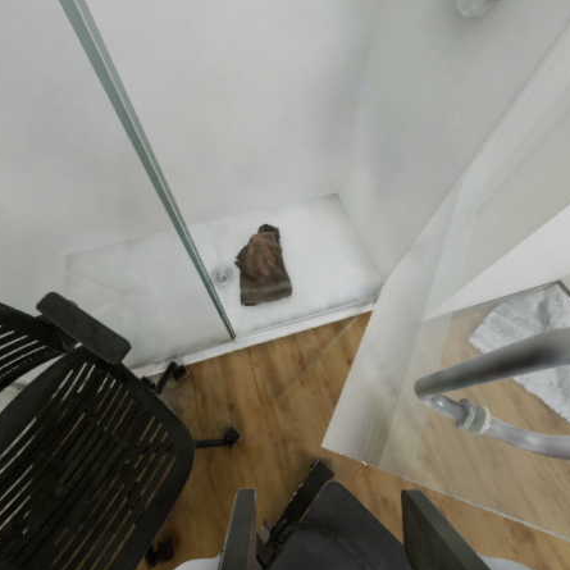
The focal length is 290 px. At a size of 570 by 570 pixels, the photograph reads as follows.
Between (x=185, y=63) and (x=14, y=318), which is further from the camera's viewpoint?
(x=185, y=63)

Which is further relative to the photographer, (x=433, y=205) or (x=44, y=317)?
(x=433, y=205)

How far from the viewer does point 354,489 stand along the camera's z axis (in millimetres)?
1043

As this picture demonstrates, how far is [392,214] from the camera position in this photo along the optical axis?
1223 mm

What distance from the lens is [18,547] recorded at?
1.907ft

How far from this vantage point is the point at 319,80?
110.7cm

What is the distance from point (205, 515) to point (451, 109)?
151.5 centimetres

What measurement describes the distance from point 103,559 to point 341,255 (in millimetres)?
1345

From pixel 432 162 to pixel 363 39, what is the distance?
529mm

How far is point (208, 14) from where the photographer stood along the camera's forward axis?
2.759 ft

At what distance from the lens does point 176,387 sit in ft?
3.892

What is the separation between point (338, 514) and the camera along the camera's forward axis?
0.412 metres

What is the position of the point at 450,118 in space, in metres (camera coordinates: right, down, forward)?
(0.468, -0.473, 0.829)

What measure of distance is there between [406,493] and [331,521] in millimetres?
415

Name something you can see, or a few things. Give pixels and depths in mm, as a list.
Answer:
- brown towel [267, 270]: 1411 mm
- black chair [62, 332]: 613 mm
- shower tray [325, 267]: 1465 mm

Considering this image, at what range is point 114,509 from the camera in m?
0.621

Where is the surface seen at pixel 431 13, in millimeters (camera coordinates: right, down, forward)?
(399, -747, 801)

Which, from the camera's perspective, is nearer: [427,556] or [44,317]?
[427,556]
